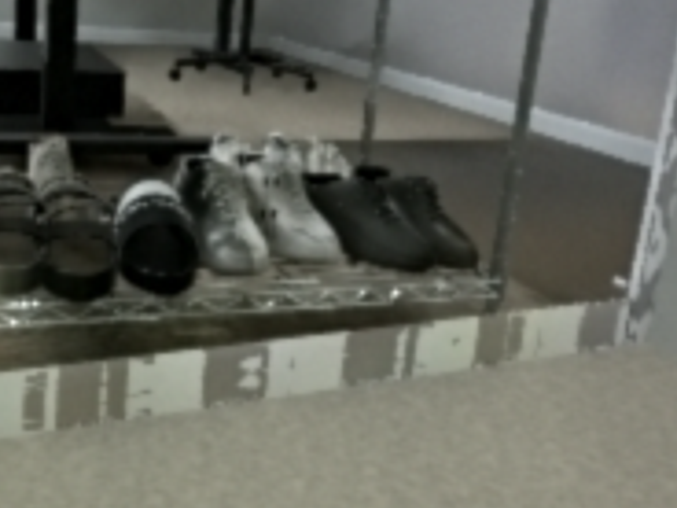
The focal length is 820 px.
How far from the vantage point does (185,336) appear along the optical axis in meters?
1.210

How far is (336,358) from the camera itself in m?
1.119

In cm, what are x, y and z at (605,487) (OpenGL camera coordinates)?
(28.6, -25.0, -102.6)

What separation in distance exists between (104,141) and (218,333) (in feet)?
2.619

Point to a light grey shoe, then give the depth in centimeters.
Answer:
(207, 189), 110.5 centimeters

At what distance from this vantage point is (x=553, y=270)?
5.609 feet

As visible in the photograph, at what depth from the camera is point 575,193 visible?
233.6 cm

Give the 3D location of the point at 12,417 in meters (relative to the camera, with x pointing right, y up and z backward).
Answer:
(-0.366, -0.180, -0.910)

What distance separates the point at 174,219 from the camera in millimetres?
1020

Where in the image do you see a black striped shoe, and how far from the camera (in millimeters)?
[152,237], 1088 millimeters

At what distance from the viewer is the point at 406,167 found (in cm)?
238.5

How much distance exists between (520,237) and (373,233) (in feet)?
2.591

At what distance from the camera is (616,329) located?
1405 millimetres

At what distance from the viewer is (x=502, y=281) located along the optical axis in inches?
48.72
